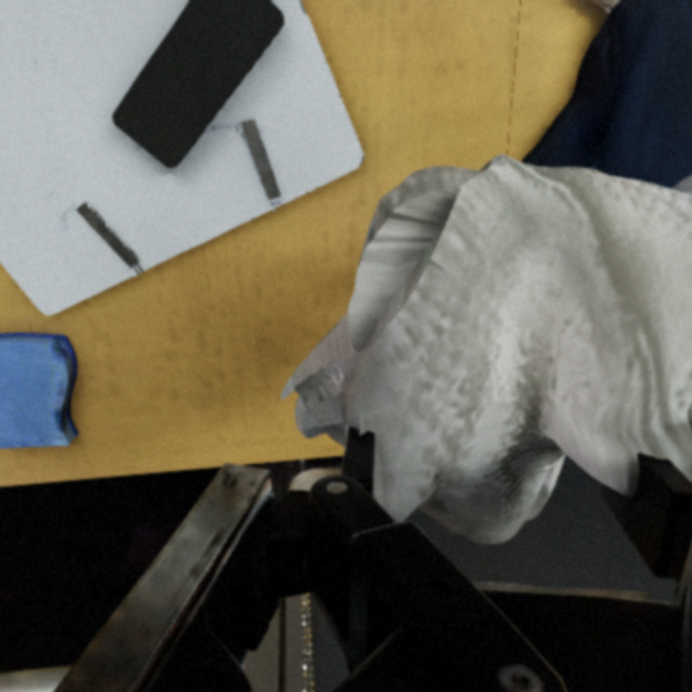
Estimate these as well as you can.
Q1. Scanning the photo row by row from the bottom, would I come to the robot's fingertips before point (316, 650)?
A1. No.

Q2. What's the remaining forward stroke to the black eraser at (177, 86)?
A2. 9.9 in ahead.

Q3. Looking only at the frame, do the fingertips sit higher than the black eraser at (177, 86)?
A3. No.

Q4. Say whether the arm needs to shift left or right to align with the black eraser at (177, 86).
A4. Left, that's it.

